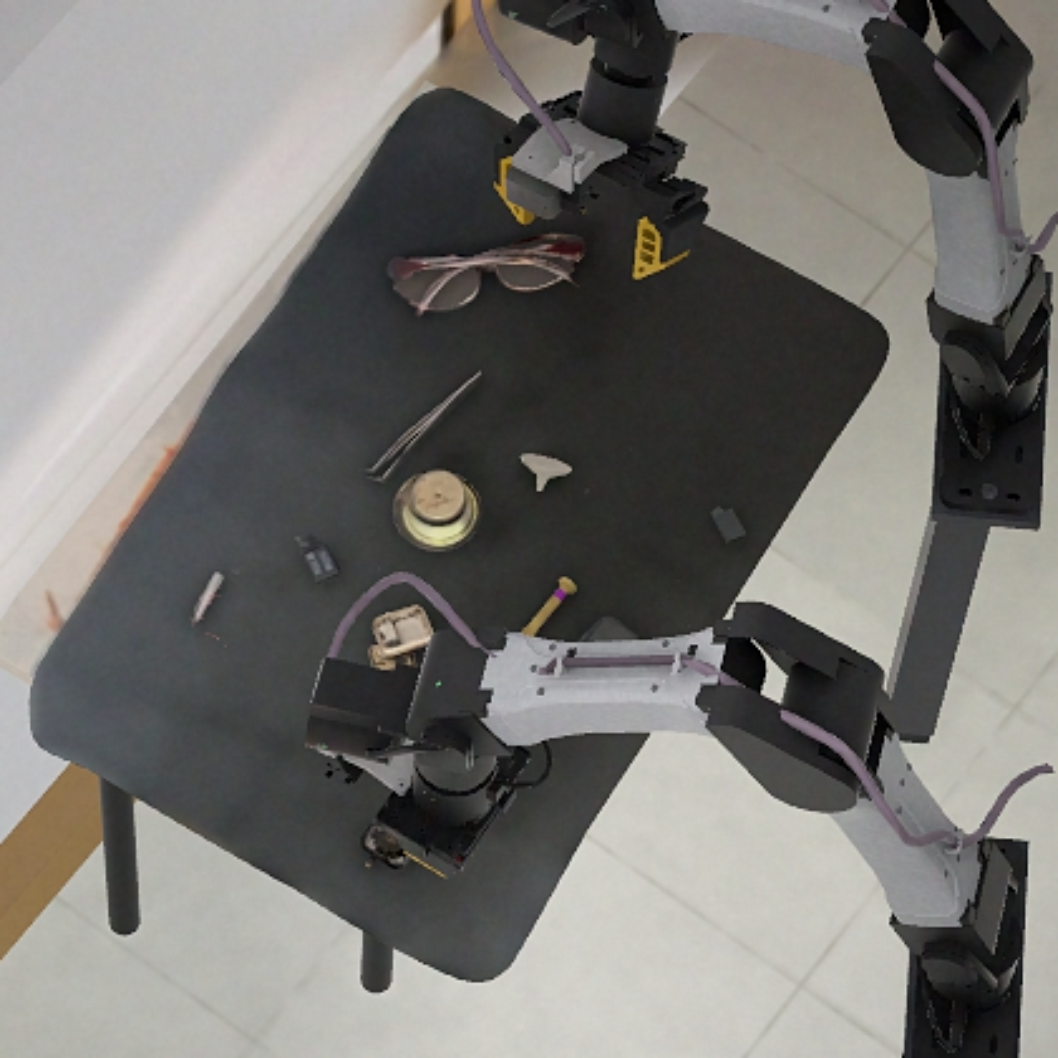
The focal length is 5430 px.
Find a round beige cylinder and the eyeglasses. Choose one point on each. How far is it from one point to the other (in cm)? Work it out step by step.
Round beige cylinder: pixel (442, 515), depth ≈ 393.7 cm
Eyeglasses: pixel (414, 278), depth ≈ 404.9 cm
Gap in the image plane ≈ 17.8 cm
Depth gap = 404.9 − 393.7 = 11.2 cm
Distance = √(gap in the image plane² + depth gap²) = √(17.8² + 11.2²) = 21.0 cm
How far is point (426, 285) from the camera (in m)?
4.048
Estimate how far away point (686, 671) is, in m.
3.472
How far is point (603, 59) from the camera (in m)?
3.821
